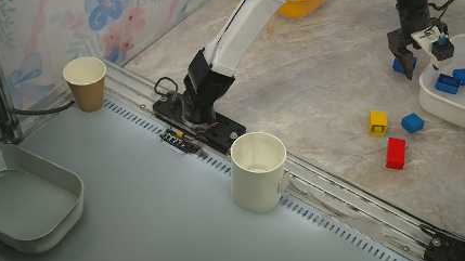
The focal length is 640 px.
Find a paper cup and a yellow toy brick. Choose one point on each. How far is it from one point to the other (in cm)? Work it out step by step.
Paper cup: pixel (81, 74), depth: about 135.4 cm
Yellow toy brick: pixel (375, 126), depth: about 129.4 cm
Difference in the image plane: about 61.9 cm
Depth difference = 135.4 - 129.4 = 6.0 cm
Distance = sqrt(difference in the image plane^2 + depth difference^2) = sqrt(61.9^2 + 6.0^2) = 62.2 cm
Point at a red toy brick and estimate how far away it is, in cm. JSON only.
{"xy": [395, 146], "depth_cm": 125.2}
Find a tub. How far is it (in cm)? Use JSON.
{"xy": [31, 187], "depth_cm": 120.6}
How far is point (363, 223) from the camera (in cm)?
115.0
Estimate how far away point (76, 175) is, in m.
1.143
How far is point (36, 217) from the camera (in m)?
1.158
